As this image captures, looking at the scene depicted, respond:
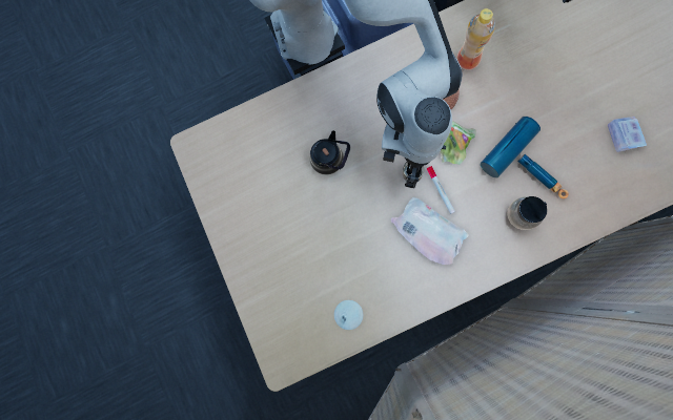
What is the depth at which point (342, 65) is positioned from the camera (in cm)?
132.5

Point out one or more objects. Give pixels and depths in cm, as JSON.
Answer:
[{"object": "purple box", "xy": [620, 132], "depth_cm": 119.6}, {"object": "teal cylinder", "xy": [524, 134], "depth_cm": 117.8}, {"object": "black kettle", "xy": [338, 162], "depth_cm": 121.3}, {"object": "drink bottle", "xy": [480, 38], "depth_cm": 111.8}, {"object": "glass jar", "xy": [514, 205], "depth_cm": 114.3}]

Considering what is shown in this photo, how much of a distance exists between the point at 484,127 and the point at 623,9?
1.779 ft

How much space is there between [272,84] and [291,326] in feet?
4.240

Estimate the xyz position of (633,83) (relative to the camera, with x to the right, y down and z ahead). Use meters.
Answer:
(0.833, -0.355, 1.245)

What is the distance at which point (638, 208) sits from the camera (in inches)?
46.43

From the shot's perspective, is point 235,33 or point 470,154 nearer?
point 470,154

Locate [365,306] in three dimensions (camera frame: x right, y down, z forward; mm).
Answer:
(77, 257, 1186)

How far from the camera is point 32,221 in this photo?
2060mm

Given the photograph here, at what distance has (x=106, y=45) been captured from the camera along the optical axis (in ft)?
7.241

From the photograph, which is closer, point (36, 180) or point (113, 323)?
point (113, 323)

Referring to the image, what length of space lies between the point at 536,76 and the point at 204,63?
1.529 meters

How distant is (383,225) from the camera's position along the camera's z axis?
1.224 m

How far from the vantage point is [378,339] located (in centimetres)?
116.7

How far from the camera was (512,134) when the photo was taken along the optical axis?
1185 millimetres

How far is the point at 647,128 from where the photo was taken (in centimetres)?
121.8

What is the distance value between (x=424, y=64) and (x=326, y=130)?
1.496 feet
